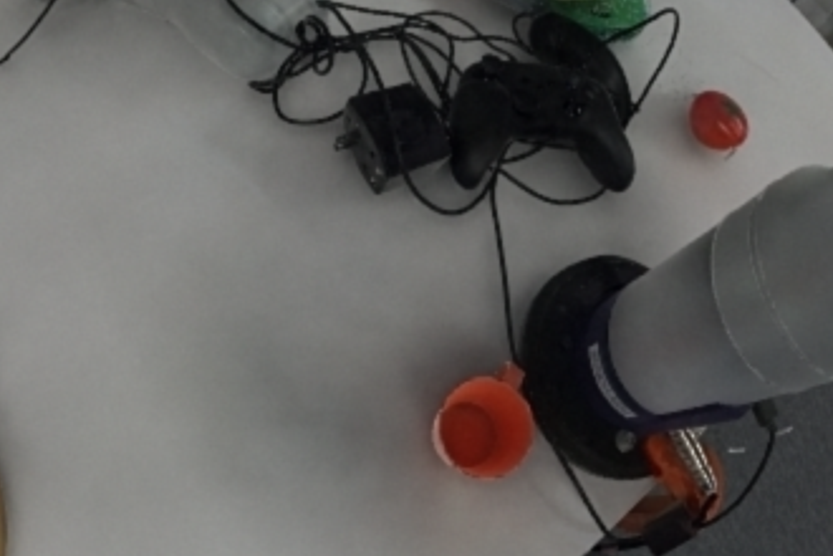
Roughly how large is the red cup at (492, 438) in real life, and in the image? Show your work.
Real size ≈ 5.9 cm
Edges: (467, 380), (507, 472)
Apparent size = √((507 − 467)² + (472 − 380)²) = 100 px
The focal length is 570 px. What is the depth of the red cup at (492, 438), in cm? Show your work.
Distance from the camera = focal length × real size ÷ apparent size = 570 × 5.9 ÷ 100 = 33.6 cm
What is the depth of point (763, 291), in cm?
18.1
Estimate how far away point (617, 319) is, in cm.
30.0
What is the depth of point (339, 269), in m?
0.371
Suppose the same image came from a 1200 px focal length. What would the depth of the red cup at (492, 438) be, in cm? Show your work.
Distance from the camera = focal length × real size ÷ apparent size = 1200 × 5.9 ÷ 100 = 70.8 cm
